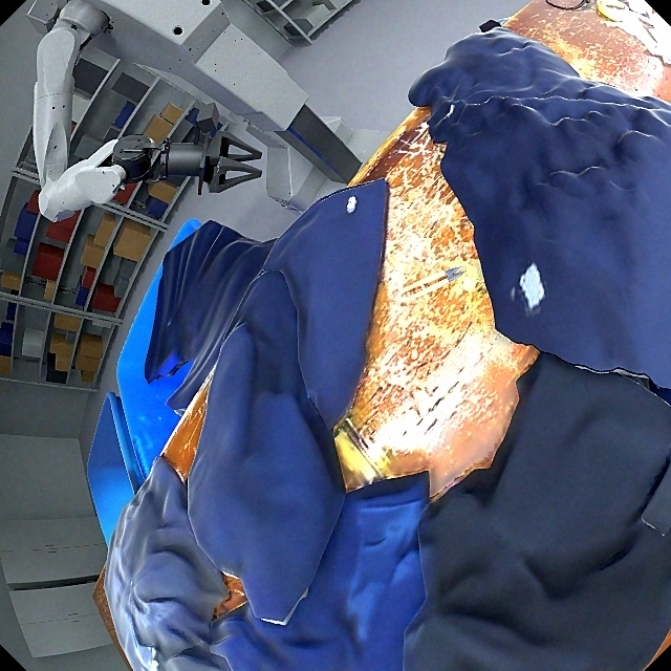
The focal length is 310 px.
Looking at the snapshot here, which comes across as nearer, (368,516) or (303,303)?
(368,516)

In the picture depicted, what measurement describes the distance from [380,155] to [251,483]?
604 millimetres

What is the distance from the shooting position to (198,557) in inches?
22.65

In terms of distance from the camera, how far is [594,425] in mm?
229

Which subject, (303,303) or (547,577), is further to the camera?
(303,303)

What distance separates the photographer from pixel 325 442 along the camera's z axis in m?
0.46

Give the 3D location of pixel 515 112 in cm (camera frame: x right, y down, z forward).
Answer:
(24.1, -29.8, 29.7)

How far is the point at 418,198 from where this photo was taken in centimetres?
45.5

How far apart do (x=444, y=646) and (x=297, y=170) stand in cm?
147.8

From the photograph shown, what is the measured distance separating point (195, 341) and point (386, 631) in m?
0.94

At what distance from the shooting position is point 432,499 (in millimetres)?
370

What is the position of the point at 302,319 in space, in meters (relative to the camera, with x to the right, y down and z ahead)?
(-0.053, -0.026, 0.504)

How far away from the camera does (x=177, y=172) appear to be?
15.97 inches

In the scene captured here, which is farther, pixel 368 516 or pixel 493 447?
pixel 368 516

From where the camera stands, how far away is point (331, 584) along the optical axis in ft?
1.27

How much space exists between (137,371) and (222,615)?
1.11 m

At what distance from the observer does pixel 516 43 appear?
33.5 cm

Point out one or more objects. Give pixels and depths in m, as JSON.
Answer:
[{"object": "navy garment", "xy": [261, 482], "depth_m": 0.420}]
